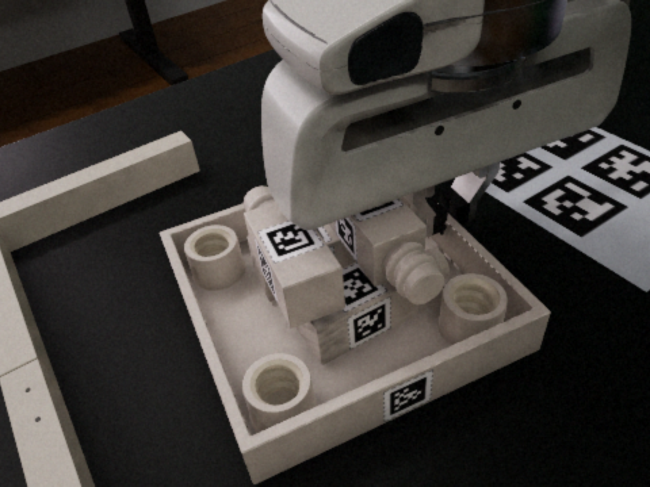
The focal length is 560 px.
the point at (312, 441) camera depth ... 25.5 centimetres
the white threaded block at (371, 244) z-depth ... 27.3 centimetres
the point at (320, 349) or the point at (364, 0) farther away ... The point at (320, 349)
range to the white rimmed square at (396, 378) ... 25.7 centimetres
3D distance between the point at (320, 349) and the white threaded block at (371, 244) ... 6.1 centimetres
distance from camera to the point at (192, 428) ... 28.1 centimetres
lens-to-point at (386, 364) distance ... 29.2 centimetres
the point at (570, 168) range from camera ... 41.1 centimetres
